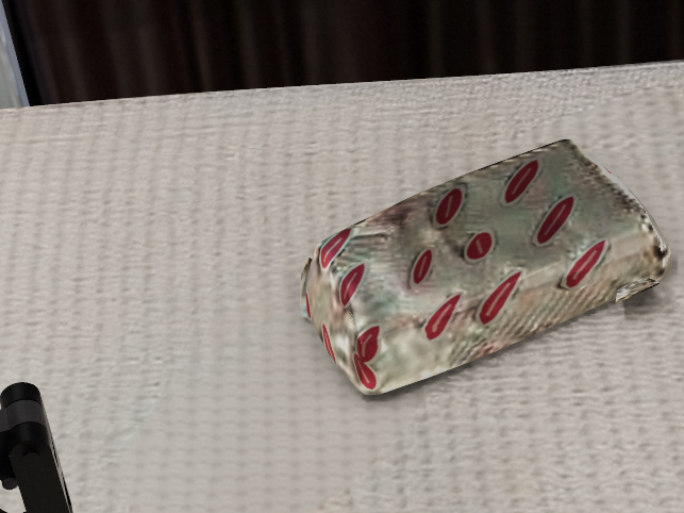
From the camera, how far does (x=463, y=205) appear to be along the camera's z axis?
2.680 feet

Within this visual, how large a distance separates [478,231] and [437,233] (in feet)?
0.060

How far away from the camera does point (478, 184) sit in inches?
32.57

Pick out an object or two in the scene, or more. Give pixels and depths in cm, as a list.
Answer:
- silver foil snack bag (548, 234): 80.3 cm

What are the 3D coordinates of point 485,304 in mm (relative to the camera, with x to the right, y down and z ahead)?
(63, 21, 783)

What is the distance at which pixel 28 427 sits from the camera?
1.670 feet

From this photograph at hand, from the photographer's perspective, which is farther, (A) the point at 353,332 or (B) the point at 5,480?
(A) the point at 353,332

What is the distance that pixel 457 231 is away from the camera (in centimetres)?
80.6

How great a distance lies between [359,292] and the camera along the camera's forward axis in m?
0.782

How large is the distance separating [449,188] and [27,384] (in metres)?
0.343

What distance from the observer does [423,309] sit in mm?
777

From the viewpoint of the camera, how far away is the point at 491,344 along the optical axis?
0.792 m

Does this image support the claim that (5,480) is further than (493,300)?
No

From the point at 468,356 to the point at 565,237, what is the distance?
0.069m

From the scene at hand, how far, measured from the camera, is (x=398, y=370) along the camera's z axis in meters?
0.779

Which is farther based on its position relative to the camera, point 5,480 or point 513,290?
point 513,290

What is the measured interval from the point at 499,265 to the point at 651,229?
0.074 metres

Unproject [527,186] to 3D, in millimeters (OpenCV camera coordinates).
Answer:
(85, -32, 825)
